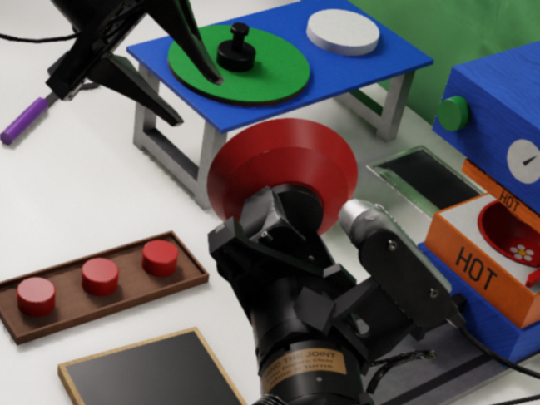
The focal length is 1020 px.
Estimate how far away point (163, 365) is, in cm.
93.6
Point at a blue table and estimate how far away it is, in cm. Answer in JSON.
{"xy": [375, 55], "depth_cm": 117.4}
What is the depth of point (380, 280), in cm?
56.0
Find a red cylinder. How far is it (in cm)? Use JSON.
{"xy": [97, 275], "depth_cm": 99.4}
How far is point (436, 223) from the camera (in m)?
1.011
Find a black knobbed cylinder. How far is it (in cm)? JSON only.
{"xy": [236, 56], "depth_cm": 108.9}
